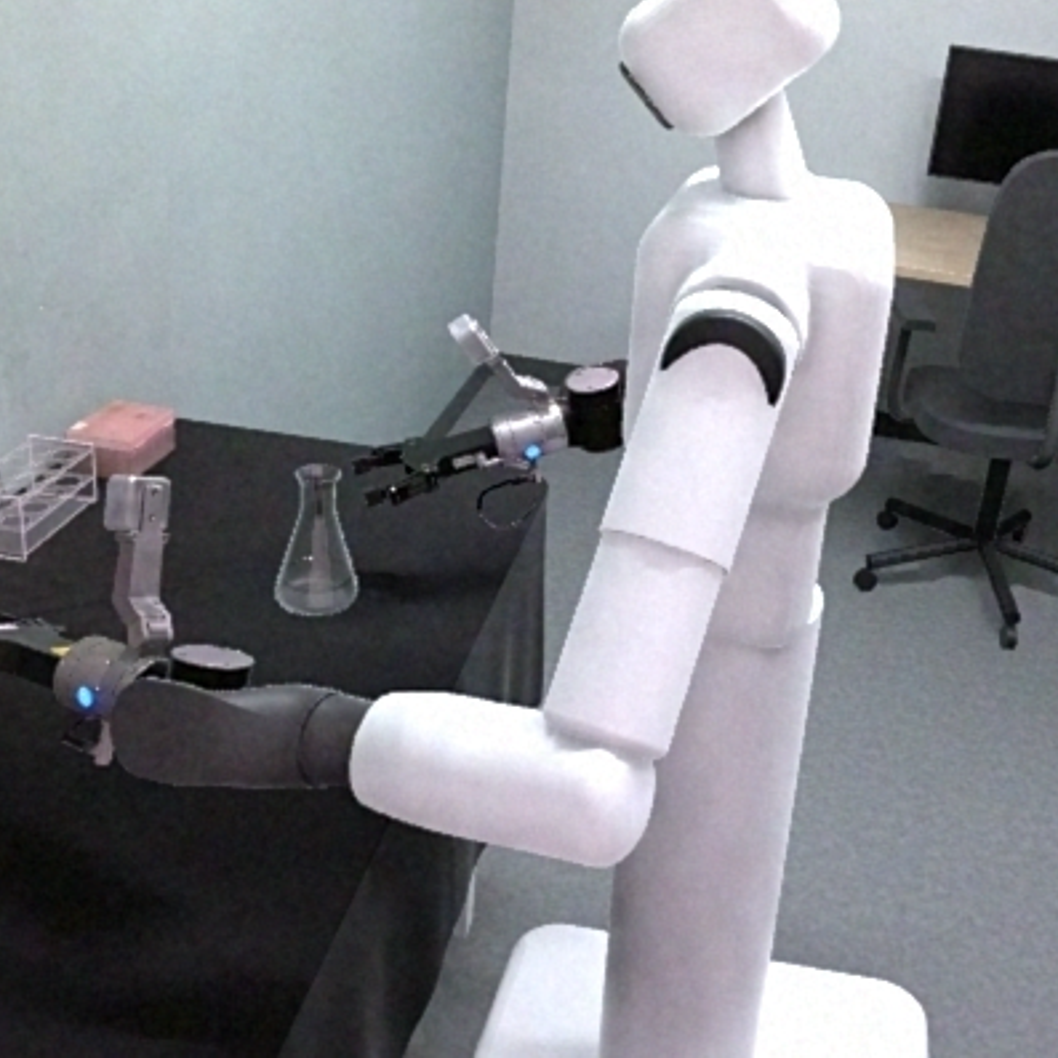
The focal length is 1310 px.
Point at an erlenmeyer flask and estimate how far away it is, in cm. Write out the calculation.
Location: (315, 531)
Opposite edges: (315, 464), (315, 614)
Apparent size = 614 - 464 = 150 px
Actual size ≈ 15.7 cm
Distance from the camera = focal length · actual size / apparent size = 1310 · 15.7 / 150 = 137.1 cm
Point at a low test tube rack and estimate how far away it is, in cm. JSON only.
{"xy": [51, 459], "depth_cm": 149.3}
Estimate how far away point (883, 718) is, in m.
2.65
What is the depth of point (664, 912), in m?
1.25
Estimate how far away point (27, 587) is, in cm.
136.8
